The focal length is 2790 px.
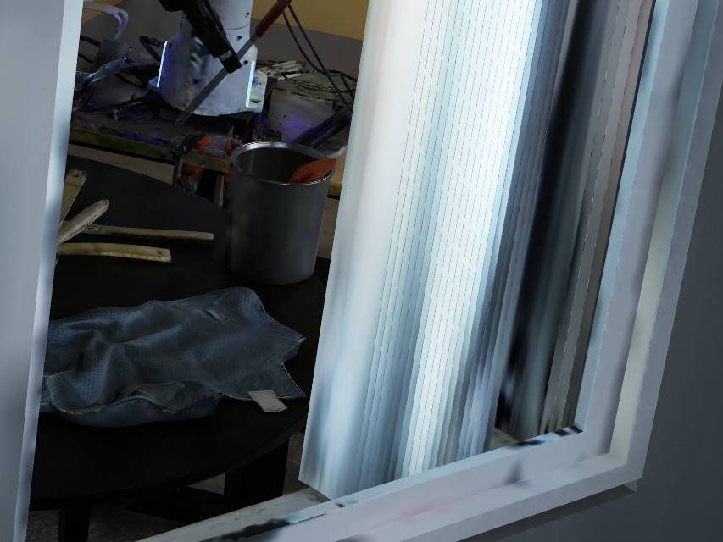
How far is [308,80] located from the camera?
4632 millimetres

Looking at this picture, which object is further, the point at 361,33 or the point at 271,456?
the point at 361,33

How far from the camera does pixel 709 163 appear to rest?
10.138ft

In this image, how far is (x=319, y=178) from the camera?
382.8 centimetres

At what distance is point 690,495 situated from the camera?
3338 mm

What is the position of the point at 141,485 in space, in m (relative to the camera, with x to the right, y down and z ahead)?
(-0.262, 0.256, 3.327)

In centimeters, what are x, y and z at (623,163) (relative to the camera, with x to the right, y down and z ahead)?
(29.8, -12.2, 317.4)

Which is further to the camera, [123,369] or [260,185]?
[260,185]

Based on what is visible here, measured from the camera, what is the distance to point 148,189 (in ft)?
13.49

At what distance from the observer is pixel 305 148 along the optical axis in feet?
12.86

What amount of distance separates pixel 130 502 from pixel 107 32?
791mm

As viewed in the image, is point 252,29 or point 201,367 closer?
point 201,367

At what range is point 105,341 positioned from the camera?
3.61 metres

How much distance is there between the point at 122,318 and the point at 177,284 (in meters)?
0.17

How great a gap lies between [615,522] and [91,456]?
636 millimetres

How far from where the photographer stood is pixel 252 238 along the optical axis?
384.8 cm

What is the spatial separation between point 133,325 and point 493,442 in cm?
62.0

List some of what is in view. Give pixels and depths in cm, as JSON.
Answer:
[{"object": "wooden spatula", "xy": [83, 221], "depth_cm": 388.8}, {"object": "silver metal container", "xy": [279, 239], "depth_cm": 384.1}, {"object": "utensil", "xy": [277, 8], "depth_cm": 379.2}, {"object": "red-orange spatula", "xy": [323, 165], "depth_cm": 378.7}, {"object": "blue-grey cloth", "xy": [104, 364], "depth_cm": 352.9}]
